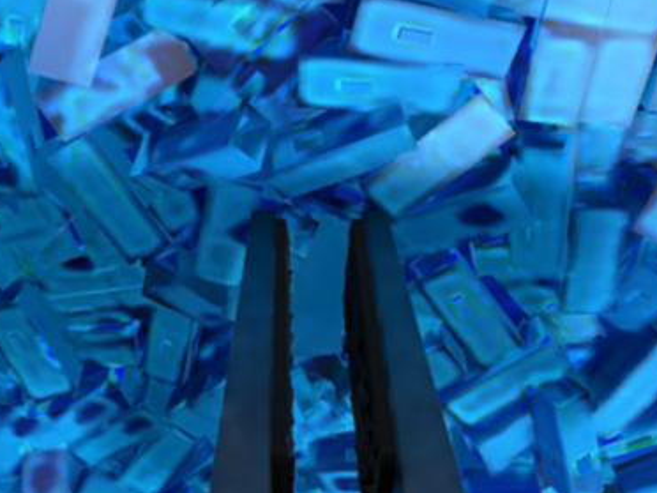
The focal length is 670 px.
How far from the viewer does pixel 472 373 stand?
0.149 metres

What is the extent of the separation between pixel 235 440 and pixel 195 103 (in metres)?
0.053

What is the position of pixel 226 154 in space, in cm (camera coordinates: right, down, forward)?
(-1.6, -1.5, 10.4)

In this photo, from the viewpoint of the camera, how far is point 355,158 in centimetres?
11.2

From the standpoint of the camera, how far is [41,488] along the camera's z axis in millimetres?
154

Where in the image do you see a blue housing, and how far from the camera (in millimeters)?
(355, 136), 109 millimeters

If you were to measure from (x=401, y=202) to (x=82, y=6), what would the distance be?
2.43 inches

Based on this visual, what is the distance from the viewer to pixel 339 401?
0.146m

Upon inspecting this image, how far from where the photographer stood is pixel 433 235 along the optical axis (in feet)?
0.397

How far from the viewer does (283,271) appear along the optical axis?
0.347 ft

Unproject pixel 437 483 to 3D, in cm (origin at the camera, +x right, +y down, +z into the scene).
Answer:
(1.2, 2.7, 8.2)

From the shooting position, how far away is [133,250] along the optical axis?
4.93 inches

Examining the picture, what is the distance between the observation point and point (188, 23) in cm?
10.0

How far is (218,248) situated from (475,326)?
0.053 m
